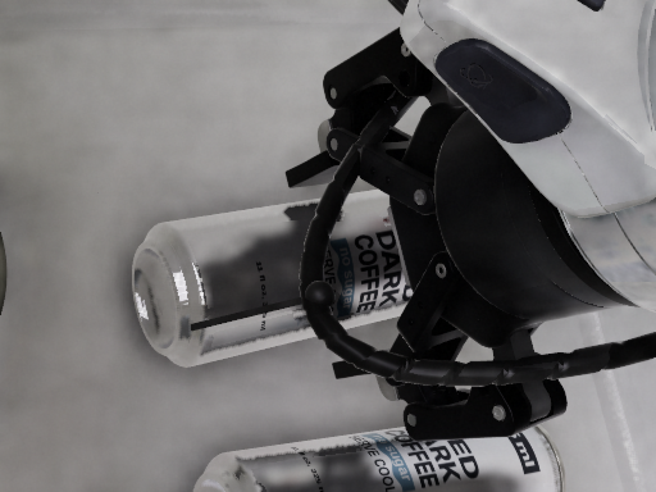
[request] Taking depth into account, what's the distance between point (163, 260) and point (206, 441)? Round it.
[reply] 3 in.
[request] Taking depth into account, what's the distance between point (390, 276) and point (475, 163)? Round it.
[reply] 5 in.
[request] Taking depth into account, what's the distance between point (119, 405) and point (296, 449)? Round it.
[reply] 3 in.
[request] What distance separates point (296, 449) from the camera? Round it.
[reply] 15 in.
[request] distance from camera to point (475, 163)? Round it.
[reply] 11 in.
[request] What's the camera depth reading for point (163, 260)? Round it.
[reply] 15 in.
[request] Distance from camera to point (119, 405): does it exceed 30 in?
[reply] No.
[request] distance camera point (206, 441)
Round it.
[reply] 16 in.
